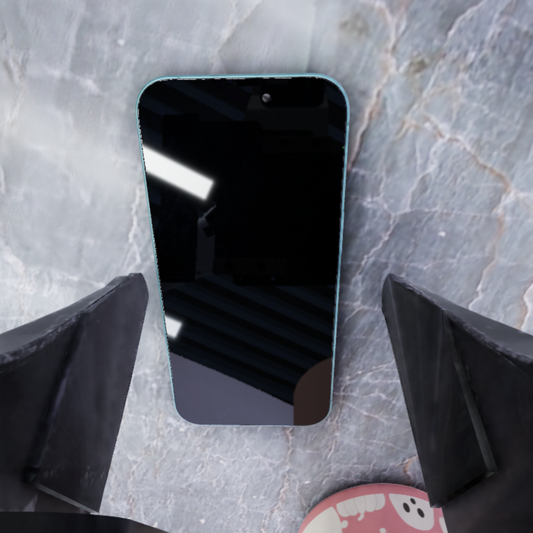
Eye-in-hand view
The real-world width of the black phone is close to 2.8 inches.
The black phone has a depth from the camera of 6.9 inches.
